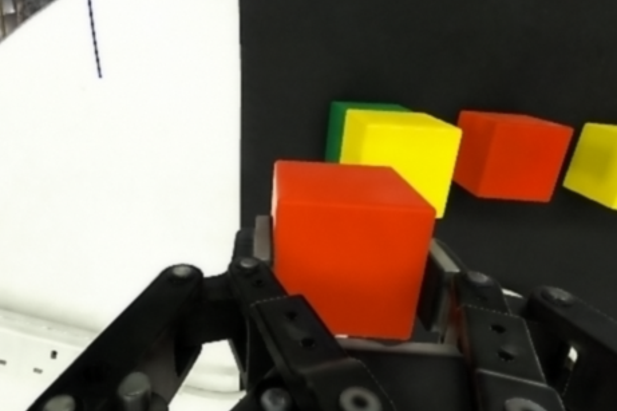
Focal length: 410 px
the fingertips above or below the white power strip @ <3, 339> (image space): above
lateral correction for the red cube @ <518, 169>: right
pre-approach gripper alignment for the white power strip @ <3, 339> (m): 0.25 left / 0.16 down
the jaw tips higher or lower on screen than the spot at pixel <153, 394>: higher
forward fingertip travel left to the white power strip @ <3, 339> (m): 0.13
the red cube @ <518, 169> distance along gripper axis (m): 0.11
